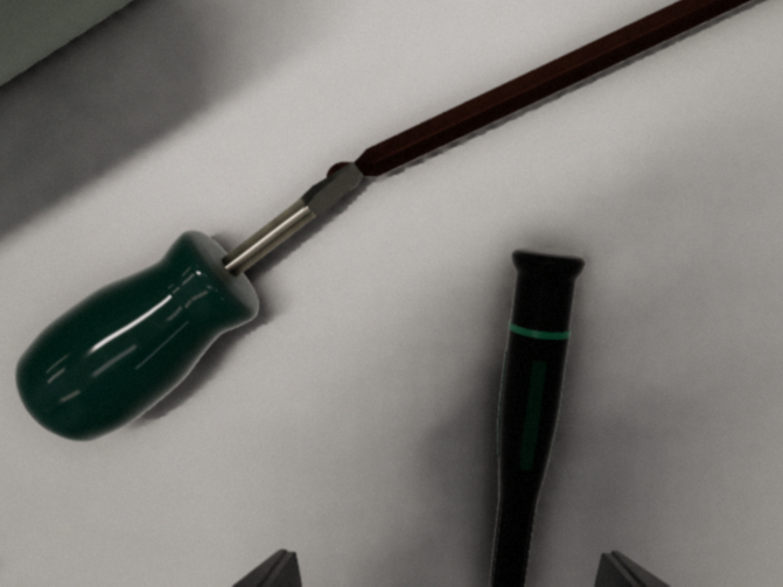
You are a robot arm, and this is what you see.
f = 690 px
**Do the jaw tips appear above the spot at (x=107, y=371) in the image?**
No.

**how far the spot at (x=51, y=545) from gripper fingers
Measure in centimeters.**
My estimate: 14.1 centimetres.

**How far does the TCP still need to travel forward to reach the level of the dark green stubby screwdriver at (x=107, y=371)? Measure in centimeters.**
It's 4.7 centimetres.

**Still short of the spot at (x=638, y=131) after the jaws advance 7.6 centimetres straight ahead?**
yes

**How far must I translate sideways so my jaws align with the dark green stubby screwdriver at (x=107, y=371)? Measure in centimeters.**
That's 7.7 centimetres left.

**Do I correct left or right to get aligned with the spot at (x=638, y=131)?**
Right.

